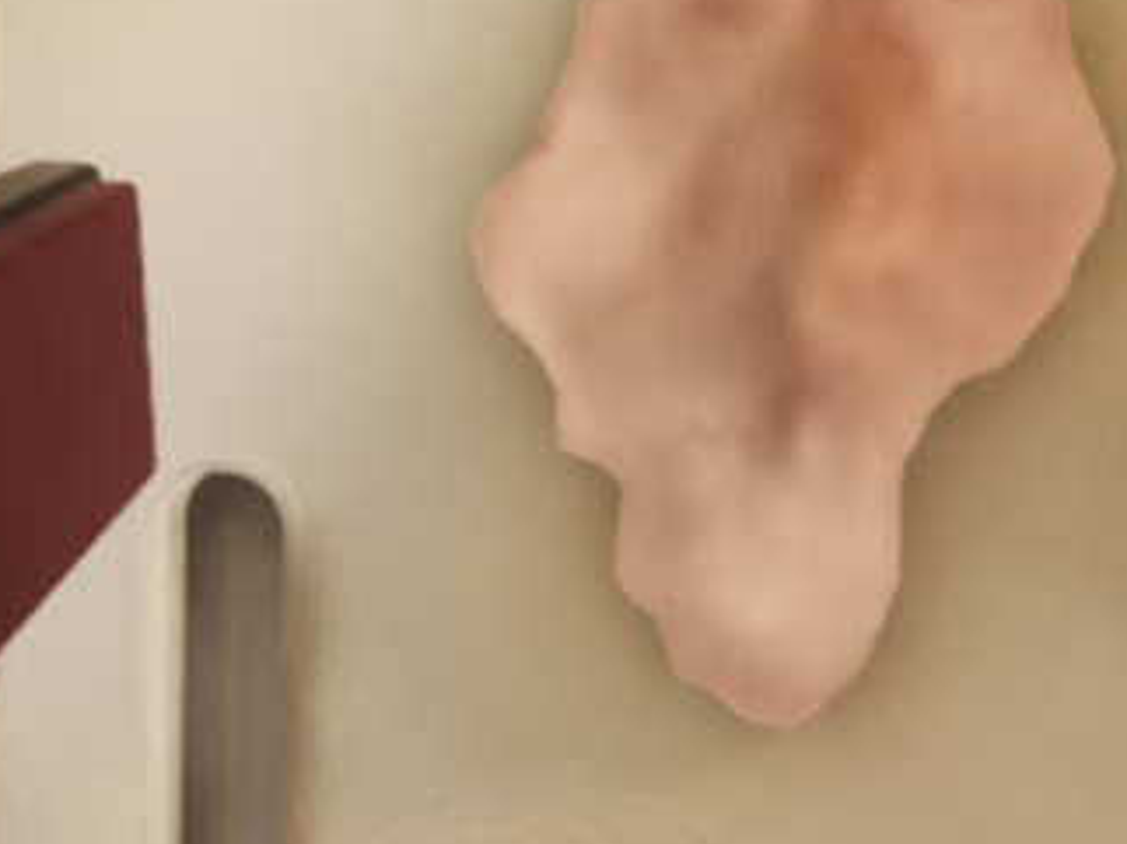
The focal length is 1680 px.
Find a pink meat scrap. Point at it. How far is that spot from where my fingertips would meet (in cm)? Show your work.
Where the fingertips would meet: pixel (668, 329), depth ≈ 12.5 cm
Pink meat scrap: pixel (890, 211), depth ≈ 16.7 cm
Forward = object depth - fingertip depth = 16.7 - 12.5 = 4.2 cm
Right of the fingertips ≈ 2.3 cm
Down from the fingertips ≈ -1.7 cm
Distance = √(forward² + right² + down²) = √(4.2² + 2.3² + (-1.7)²) = 5.1 cm
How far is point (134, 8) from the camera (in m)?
0.18
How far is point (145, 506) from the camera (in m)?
0.18
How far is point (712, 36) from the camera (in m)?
0.17
